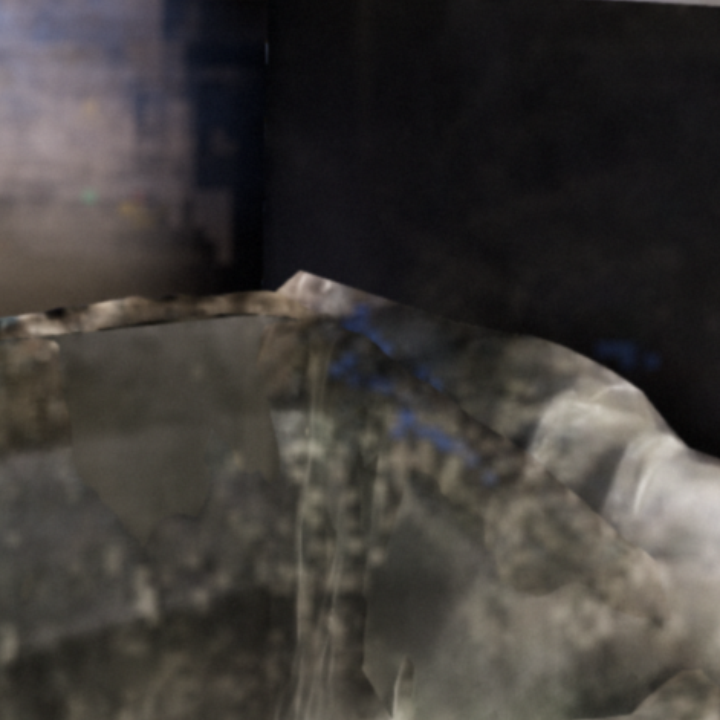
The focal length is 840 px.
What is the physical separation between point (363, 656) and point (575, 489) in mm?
201

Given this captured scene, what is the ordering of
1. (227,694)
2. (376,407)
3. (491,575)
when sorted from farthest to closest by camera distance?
(227,694) → (376,407) → (491,575)

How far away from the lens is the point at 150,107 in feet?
2.116

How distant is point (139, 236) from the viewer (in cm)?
67.9

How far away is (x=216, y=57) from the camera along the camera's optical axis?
2.146 feet

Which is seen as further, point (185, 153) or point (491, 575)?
point (185, 153)

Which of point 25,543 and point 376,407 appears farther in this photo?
point 25,543

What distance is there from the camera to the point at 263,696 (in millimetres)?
604

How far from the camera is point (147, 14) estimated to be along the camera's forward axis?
61.9 cm

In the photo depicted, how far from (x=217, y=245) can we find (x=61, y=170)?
13.9 cm

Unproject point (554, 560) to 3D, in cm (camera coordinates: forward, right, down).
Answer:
(32.1, 7.4, 7.7)

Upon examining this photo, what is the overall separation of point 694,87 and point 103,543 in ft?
1.352

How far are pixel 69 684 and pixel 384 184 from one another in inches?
15.02

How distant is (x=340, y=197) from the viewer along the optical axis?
0.604 m

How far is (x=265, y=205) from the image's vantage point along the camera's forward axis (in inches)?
28.63

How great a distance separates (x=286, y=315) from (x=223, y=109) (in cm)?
23.6

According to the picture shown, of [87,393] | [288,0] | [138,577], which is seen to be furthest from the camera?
[288,0]

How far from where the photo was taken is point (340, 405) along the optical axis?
47.2cm

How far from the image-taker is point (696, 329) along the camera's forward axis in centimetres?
34.5

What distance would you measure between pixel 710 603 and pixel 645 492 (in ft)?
0.178

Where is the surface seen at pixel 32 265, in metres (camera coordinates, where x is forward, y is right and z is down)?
(0.647, -0.251, -0.073)

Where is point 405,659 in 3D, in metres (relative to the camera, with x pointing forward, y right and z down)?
(0.426, 0.023, 0.153)

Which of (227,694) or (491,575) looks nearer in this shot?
(491,575)
